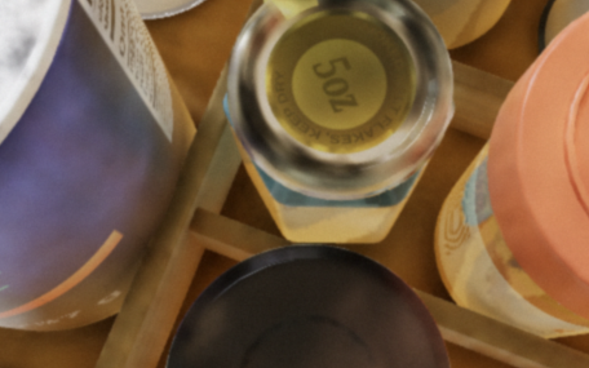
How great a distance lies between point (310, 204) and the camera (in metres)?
0.186

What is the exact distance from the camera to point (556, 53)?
0.449ft

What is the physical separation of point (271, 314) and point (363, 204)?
5.3 centimetres

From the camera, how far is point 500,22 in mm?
256

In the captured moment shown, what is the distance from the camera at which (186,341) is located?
139 millimetres

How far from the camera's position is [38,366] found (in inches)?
9.40

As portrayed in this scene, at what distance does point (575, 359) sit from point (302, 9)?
0.104 m

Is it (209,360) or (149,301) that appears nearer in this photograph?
(209,360)

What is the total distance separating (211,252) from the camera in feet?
0.801

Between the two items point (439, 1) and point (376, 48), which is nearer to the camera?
point (376, 48)

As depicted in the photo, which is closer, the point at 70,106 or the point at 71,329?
the point at 70,106

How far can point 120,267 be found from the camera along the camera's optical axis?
19.9 cm

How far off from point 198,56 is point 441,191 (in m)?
0.082

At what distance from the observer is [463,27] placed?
23.6 cm

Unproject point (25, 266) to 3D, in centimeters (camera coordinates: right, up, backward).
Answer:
(-4.7, -1.4, -15.3)

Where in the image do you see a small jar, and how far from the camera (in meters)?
(320,84), 0.175 meters

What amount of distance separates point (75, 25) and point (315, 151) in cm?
6.6

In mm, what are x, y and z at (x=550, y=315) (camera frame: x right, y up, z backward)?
(52, -27, -172)
